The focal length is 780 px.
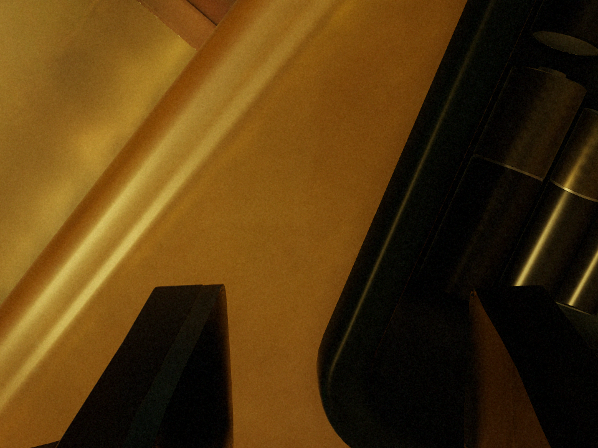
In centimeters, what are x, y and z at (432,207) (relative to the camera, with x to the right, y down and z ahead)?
(2.0, -0.3, 11.8)

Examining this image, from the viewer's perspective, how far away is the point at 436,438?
0.437 ft

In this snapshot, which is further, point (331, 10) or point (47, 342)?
point (47, 342)

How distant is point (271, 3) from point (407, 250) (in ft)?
0.223

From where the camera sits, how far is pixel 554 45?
15.6 centimetres

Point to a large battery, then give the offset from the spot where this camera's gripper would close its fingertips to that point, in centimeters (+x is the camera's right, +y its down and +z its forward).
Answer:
[548, 116], offset (4.3, -3.6, 7.1)

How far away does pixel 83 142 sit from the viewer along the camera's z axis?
337 mm

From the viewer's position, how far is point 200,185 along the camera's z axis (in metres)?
0.171

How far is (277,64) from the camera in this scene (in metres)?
0.163

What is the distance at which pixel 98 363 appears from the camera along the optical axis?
0.603 feet

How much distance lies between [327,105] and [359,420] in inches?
2.70

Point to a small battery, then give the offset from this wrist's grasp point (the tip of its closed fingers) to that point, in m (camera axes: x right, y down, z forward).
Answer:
(594,140), offset (0.055, -0.032, 0.078)

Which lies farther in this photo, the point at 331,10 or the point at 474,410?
the point at 331,10

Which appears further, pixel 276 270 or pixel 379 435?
pixel 276 270

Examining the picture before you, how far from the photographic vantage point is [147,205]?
0.173 meters

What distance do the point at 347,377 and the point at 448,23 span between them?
0.078m

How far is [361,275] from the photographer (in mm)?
123

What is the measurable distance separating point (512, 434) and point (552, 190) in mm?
113

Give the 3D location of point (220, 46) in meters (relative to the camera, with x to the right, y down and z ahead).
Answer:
(-0.016, -0.037, 0.165)
